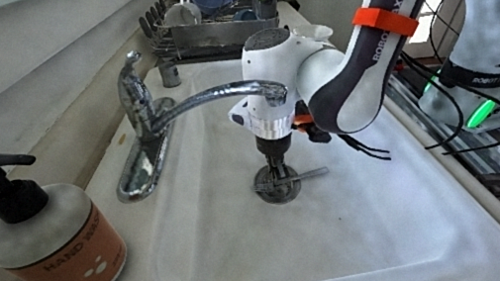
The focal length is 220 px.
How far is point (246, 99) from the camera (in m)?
0.461
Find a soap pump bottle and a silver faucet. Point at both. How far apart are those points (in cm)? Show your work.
Soap pump bottle: pixel (43, 246), depth ~ 16.5 cm
Silver faucet: pixel (135, 173), depth ~ 33.5 cm
Offset in the image plane ~ 3.0 cm
Depth offset = 33.5 - 16.5 = 17.0 cm
Straight-line distance = sqrt(offset in the image plane**2 + depth offset**2) = sqrt(3.0**2 + 17.0**2) = 17.3 cm
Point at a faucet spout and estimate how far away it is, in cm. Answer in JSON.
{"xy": [274, 94], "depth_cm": 25.7}
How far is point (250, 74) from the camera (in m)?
0.328
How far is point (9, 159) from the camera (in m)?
0.144
